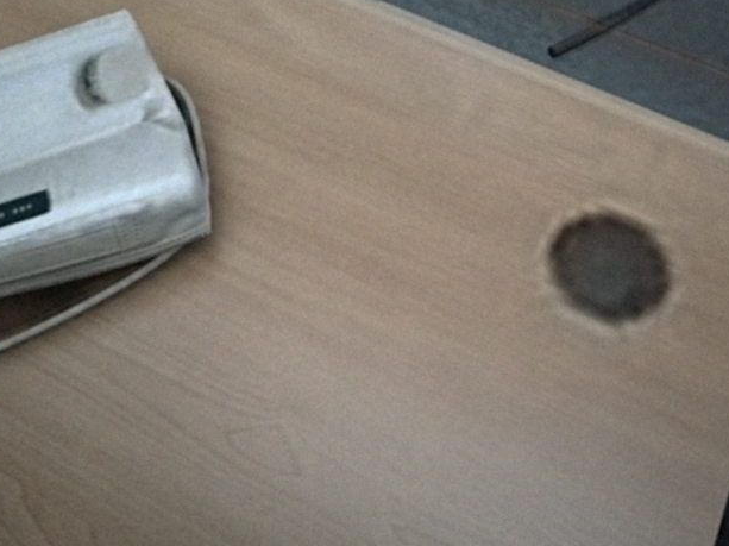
### Please estimate the fingertips' distance from the surface at x=566, y=162. I need it in inches. Tell me briefly.
About 11.6 inches from the surface at x=566, y=162.

### Do you need to move left to be aligned with the surface at x=83, y=58? Reply YES or NO.
YES

### How far are the fingers' ends from the surface at x=594, y=183? I need it in inches. Tell me briefly.
11.5 inches, roughly.

### Question for the scene: gripper goes 22 inches ahead in its facing direction — is the surface at x=83, y=58 still beyond it? Reply YES or NO.
NO

